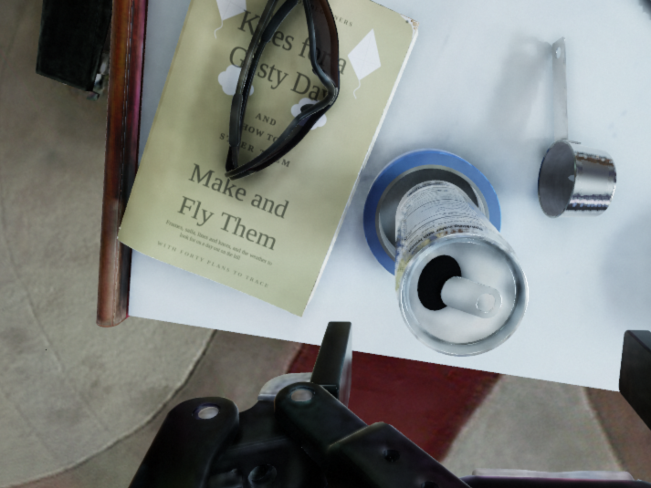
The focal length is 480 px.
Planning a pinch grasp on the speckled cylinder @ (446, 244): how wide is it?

5.3 centimeters

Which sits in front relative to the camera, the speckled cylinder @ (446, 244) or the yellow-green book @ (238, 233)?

the speckled cylinder

